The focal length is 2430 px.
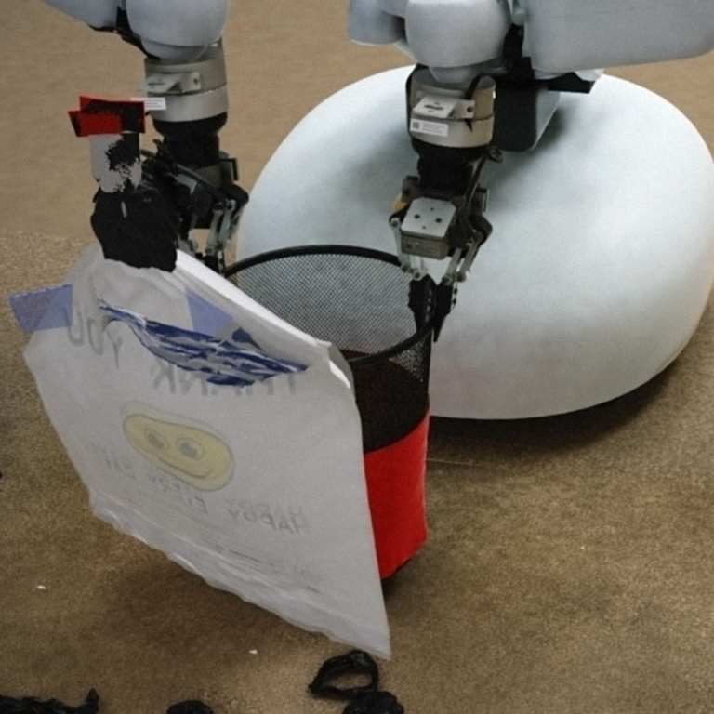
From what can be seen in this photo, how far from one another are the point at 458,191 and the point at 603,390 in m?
0.470

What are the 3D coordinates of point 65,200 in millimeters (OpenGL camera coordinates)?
(-383, 206, -3191)

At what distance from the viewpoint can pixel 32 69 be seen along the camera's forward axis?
3.574m

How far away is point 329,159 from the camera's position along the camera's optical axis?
2704 mm

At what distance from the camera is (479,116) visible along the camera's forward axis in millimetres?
2159

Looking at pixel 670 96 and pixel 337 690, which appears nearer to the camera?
pixel 337 690

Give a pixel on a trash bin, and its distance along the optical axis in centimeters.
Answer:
(391, 469), 229.3 centimeters

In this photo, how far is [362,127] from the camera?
2764 mm

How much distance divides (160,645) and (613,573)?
454mm

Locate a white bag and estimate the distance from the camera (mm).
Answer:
(254, 359), 1834 mm

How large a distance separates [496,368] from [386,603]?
302mm

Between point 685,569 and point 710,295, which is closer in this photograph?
point 685,569

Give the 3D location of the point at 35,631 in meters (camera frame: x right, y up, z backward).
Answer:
(-0.313, -0.268, -2.369)

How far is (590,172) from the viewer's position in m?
2.644

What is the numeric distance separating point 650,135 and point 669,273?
0.205m

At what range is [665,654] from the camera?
90.34 inches

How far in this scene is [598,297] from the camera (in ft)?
8.338

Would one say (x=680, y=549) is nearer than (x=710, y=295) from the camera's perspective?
Yes

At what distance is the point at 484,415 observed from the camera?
2575 mm
